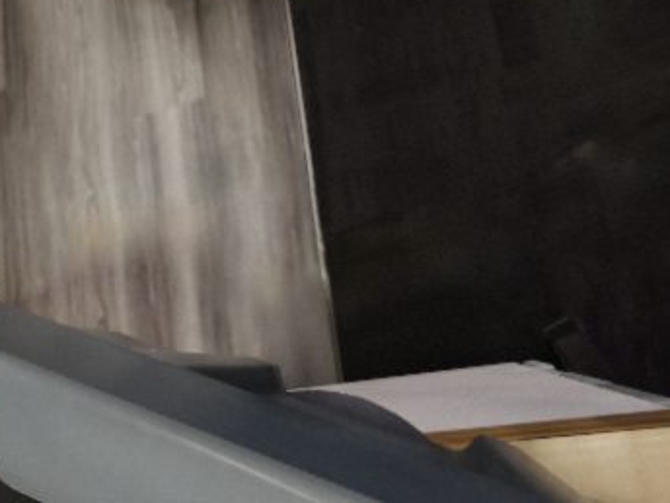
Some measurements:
Please report the distance between the lens and the point at (258, 184). (Unit: cm)
122.3
Please compute the straight-line distance between the point at (94, 402) and the point at (258, 184). (Unit: cm)
119.1
What's the depth to the point at (74, 408)? (Unit: cm)
6.2
